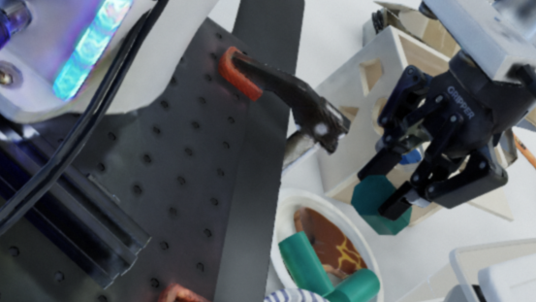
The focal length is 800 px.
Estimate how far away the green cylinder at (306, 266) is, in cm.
72.5
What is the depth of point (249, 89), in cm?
57.6
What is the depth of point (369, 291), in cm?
75.4
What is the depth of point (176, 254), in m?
0.448
